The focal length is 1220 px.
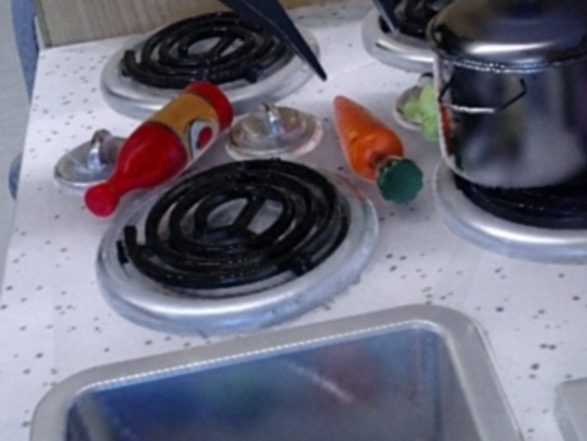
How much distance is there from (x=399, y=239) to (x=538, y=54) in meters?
0.11

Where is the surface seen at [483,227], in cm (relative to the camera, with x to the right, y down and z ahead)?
(8.8, 0.4, 56.0)

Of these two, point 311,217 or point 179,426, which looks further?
point 311,217

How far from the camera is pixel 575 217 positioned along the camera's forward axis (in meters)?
0.55

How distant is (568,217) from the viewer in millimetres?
547

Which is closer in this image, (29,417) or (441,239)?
(29,417)

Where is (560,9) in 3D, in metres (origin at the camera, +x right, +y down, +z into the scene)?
(0.121, -0.095, 0.541)

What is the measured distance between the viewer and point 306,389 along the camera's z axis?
1.735 feet

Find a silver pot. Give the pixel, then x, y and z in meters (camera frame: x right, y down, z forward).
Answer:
(550, 145), at (0.116, -0.033, 0.542)

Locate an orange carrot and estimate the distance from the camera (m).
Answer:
[372,145], 0.607 m

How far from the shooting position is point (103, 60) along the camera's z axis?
2.623 ft

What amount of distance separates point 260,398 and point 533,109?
173 mm

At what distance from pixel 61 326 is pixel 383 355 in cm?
14.7

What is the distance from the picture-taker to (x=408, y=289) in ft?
1.79

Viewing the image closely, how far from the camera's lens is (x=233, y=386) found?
1.719ft

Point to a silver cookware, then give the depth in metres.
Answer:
(493, 26), 0.539 metres

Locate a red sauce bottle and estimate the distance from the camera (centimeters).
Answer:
(171, 145), 63.5 centimeters

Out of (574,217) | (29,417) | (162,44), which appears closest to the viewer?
(29,417)

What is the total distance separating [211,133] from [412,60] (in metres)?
0.14

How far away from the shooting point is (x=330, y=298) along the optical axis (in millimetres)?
546

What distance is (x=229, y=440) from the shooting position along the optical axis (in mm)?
536
